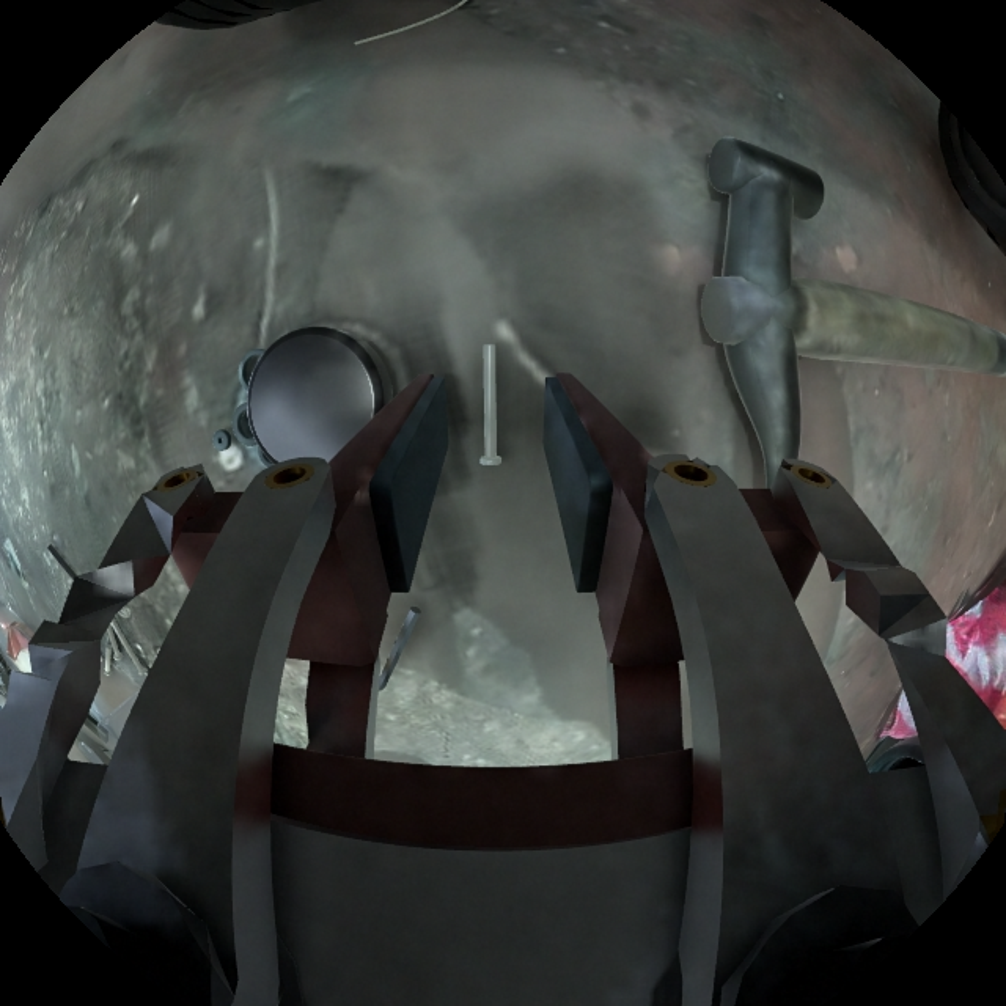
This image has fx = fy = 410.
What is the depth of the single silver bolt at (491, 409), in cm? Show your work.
Real size: about 3.7 cm
Endpoints: (491, 344), (491, 464)
Apparent size = 464 - 344 = 120 px
Depth = focal length * real size / apparent size = 410 * 3.7 / 120 = 12.6 cm
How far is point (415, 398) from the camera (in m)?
0.083
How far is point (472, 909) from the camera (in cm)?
1.3
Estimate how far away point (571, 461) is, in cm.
6.6
